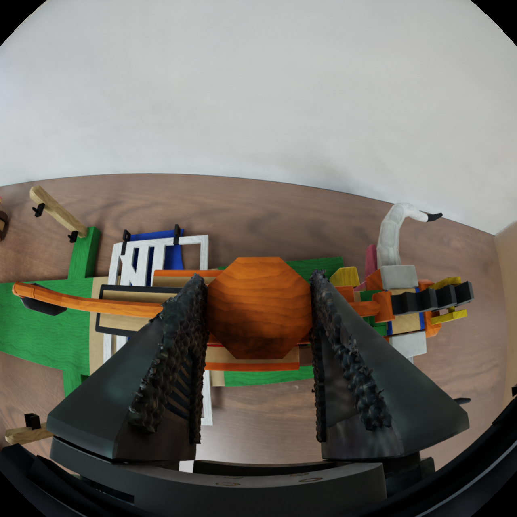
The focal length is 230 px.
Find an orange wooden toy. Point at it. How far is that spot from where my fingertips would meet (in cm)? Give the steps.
Where the fingertips would meet: at (259, 288), depth ≈ 10.2 cm
Orange wooden toy: at (277, 305), depth ≈ 8.7 cm
Forward = object depth - fingertip depth = 8.7 - 10.2 = -1.5 cm
Right of the fingertips ≈ 0.7 cm
Down from the fingertips ≈ 0.4 cm
Straight-line distance = sqrt(forward^2 + right^2 + down^2) = sqrt((-1.5)^2 + 0.7^2 + 0.4^2) = 1.7 cm
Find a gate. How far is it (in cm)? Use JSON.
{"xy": [125, 254], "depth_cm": 29.9}
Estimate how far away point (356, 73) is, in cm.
17.5
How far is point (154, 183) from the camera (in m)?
0.380
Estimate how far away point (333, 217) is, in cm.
35.2
